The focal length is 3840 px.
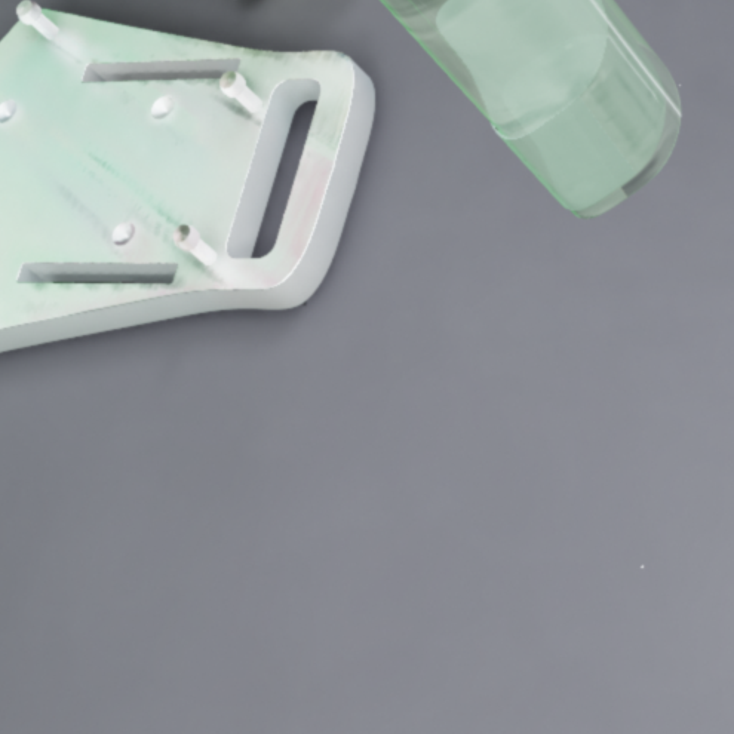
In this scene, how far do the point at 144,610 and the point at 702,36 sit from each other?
14.41 inches

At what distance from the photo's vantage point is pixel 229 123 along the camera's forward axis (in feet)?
6.05

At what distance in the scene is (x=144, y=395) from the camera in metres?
1.82

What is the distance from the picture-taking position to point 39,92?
192.1cm

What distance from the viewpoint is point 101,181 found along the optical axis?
73.67 inches

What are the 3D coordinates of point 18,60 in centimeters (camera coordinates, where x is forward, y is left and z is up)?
(194.0, 17.7, 15.6)

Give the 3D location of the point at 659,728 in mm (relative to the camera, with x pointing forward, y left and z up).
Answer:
(1598, -121, -149)

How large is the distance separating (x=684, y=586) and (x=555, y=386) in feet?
0.42

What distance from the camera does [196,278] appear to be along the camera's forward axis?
5.942 feet

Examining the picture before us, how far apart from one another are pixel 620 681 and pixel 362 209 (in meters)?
0.30

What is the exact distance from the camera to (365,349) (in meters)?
1.77

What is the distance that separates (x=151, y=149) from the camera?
73.38 inches

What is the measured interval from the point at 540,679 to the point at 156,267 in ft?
1.04

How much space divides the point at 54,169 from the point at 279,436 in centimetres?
21.1

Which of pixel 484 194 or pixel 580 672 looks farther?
pixel 484 194

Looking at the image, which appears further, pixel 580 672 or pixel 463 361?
pixel 463 361

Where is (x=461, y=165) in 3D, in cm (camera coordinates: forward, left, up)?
(178.8, -4.4, 9.4)

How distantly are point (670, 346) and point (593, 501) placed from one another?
0.254 ft

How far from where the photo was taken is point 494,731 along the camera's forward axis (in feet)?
5.38

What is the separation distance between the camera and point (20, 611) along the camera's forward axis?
1804mm
